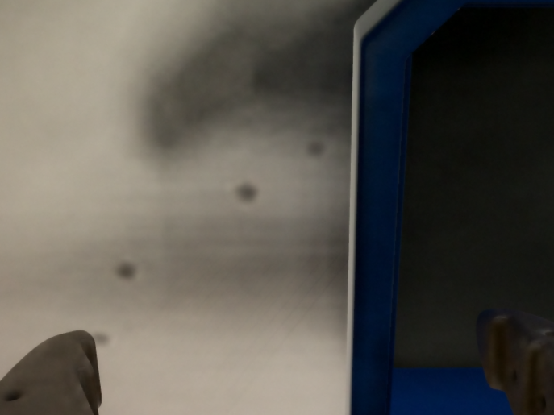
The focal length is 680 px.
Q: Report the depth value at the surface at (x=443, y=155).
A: ~13.9 centimetres
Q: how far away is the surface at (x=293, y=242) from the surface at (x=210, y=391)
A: ~4.8 centimetres
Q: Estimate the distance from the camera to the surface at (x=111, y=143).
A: ~14.5 centimetres
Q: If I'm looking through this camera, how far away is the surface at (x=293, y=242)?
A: ~15.4 centimetres
